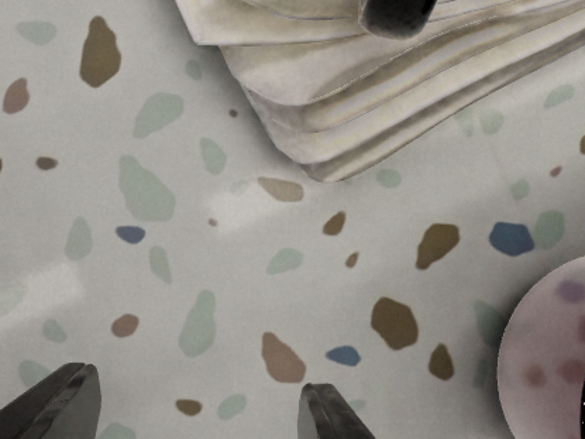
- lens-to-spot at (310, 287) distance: 28.2 cm
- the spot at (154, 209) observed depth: 28.2 cm
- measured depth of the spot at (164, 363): 27.9 cm
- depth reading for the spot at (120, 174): 28.2 cm
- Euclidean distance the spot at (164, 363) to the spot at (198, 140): 7.8 cm
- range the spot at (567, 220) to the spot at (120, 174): 15.5 cm
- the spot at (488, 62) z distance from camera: 26.9 cm
